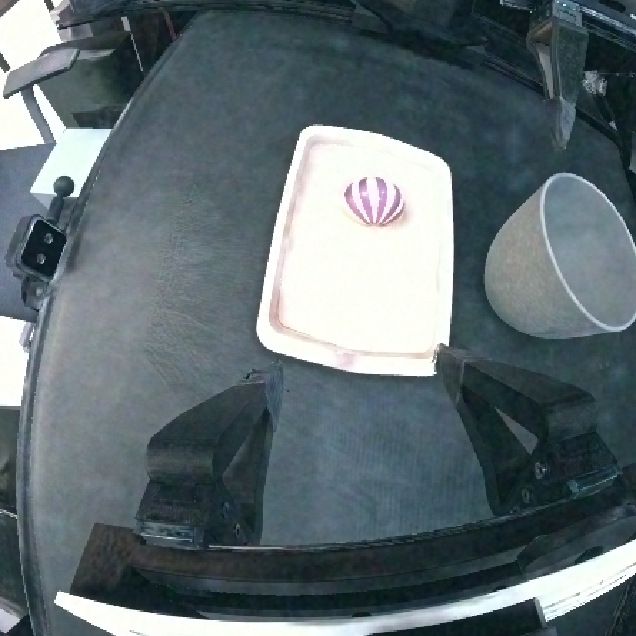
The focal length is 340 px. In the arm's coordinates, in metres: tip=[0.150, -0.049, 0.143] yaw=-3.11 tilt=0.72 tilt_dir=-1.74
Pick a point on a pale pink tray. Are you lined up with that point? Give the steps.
Pale pink tray: at (385, 290)
Where the gripper would land, going straight down: (325, 374)
Error right in the picture ≈ 0.052 m
Error up in the picture ≈ 0.063 m
Picture right, in the arm's axes = (cos(yaw), sin(yaw)) = (cos(-3.11), sin(-3.11)) = (-1.000, -0.032)
Picture up, in the arm's axes = (-sin(yaw), cos(yaw)) = (0.032, -1.000)
Move = error right · picture right + error up · picture up = 0.052 · (-1.000, -0.032) + 0.063 · (0.032, -1.000) = (-0.050, -0.065) m
Goal = tip + move = (0.150, -0.049) + (-0.050, -0.065) = (0.100, -0.114) m
Distance to move = √((-0.050)² + (-0.065)²) = 0.082 m
Lined up (within 0.02 m)? 0.082 ≥ 0.02, so no
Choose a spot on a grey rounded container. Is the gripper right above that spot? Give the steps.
Grey rounded container: at (592, 280)
Where the gripper would land, going straight down: (325, 374)
Error right in the picture ≈ 0.243 m
Error up in the picture ≈ 0.058 m
Picture right, in the arm's axes = (cos(yaw), sin(yaw)) = (cos(-3.11), sin(-3.11)) = (-1.000, -0.032)
Picture up, in the arm's axes = (-sin(yaw), cos(yaw)) = (0.032, -1.000)
Move = error right · picture right + error up · picture up = 0.243 · (-1.000, -0.032) + 0.058 · (0.032, -1.000) = (-0.241, -0.066) m
Goal = tip + move = (0.150, -0.049) + (-0.241, -0.066) = (-0.091, -0.115) m
Distance to move = √((-0.241)² + (-0.066)²) = 0.250 m
Lined up (within 0.02 m)? 0.250 ≥ 0.02, so no
